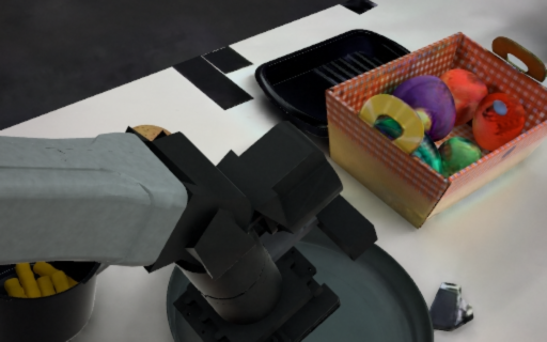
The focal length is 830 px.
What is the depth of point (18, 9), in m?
2.462
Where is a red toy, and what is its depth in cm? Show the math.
Pixel: (502, 115)
Opposite edges: (473, 133), (522, 105)
Apparent size = √((522 − 473)² + (133 − 105)²) = 56 px
Real size ≈ 6.9 cm
Depth = focal length × real size ÷ apparent size = 830 × 6.9 ÷ 56 = 102.3 cm
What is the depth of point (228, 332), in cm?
62.8
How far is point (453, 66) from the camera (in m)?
1.099
